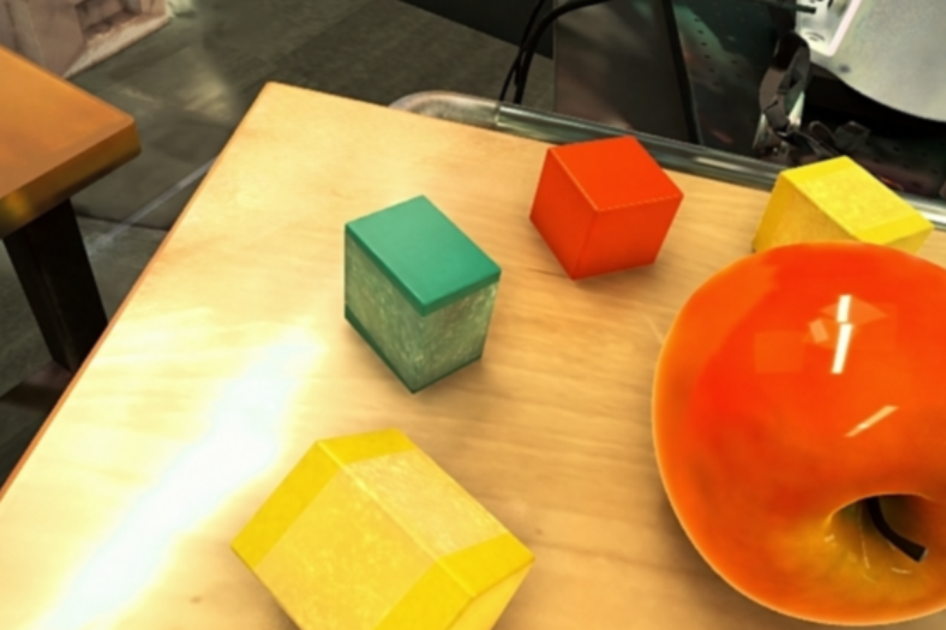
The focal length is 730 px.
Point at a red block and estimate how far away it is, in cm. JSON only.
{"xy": [592, 211], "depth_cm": 20.9}
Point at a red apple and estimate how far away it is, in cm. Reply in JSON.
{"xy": [901, 372], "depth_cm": 11.9}
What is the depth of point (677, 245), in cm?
25.0
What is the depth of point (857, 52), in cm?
56.1
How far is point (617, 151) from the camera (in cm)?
22.7
